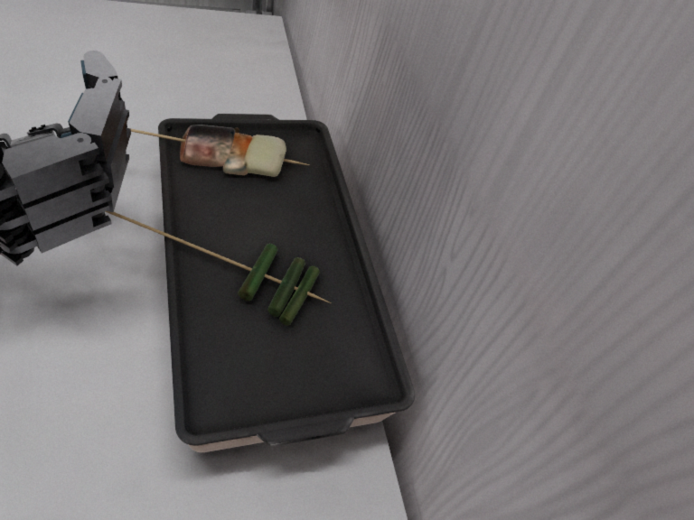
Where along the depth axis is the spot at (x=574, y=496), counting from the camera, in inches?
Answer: 11.1 in
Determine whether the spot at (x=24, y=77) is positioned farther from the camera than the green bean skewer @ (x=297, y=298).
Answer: Yes
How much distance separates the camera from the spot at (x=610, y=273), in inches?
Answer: 9.9 in
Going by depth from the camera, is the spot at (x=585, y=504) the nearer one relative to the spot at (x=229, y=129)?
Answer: Yes
